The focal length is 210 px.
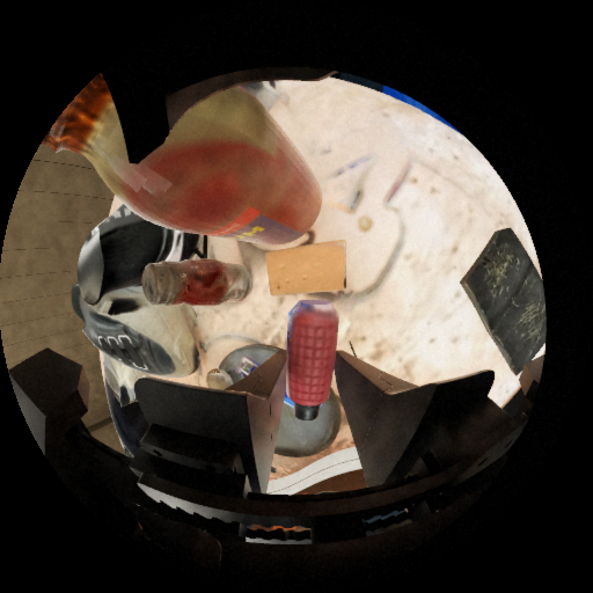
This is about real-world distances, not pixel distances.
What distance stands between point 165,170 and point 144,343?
0.194 meters

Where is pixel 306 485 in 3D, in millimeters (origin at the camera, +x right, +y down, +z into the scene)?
(10, 188, 142)

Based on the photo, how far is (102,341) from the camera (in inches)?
6.80

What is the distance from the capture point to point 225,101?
4.0 cm

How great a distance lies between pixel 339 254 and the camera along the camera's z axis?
0.445 ft

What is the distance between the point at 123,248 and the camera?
0.125 metres

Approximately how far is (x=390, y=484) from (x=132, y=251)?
211 millimetres

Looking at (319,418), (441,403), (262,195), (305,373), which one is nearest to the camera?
(441,403)

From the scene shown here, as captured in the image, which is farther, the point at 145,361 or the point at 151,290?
the point at 145,361

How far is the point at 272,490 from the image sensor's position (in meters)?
0.175

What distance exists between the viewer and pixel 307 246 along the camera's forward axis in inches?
5.64

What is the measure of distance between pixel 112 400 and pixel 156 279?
418mm

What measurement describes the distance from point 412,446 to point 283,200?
10.9 centimetres

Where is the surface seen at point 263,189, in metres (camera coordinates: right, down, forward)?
(-0.013, -0.043, 0.074)

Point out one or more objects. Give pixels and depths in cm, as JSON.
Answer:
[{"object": "small red bottle", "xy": [202, 284], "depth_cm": 12.3}, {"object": "tan block", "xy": [323, 257], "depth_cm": 14.0}, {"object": "dark grey sharpening stone", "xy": [519, 301], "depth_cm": 8.8}]

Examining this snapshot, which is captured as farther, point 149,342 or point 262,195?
point 149,342

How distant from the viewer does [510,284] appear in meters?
0.091

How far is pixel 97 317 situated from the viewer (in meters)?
0.166
